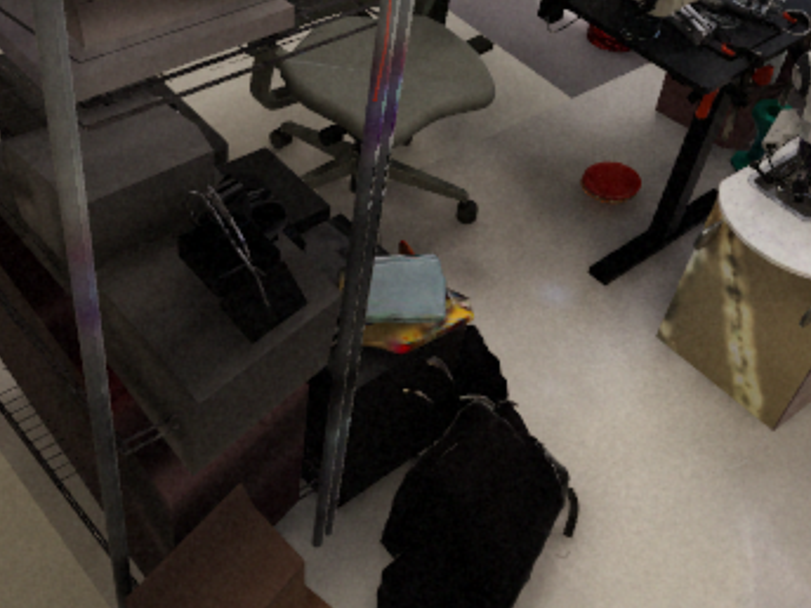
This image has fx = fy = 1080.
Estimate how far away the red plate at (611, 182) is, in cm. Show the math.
Actual size ≈ 17.9 cm
Edges: (582, 181), (641, 181)
Size in the image = 641 - 582 = 59 px
Distance = focal length · actual size / size in the image = 1080 · 17.9 / 59 = 327.7 cm
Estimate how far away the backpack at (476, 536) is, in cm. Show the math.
Actual size ≈ 32.2 cm
Edges: (396, 492), (532, 568)
Size in the image = √((532 - 396)² + (568 - 492)²) = 156 px
Distance = focal length · actual size / size in the image = 1080 · 32.2 / 156 = 222.9 cm
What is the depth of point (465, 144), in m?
3.421
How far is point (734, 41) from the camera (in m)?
2.620
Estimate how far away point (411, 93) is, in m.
2.729
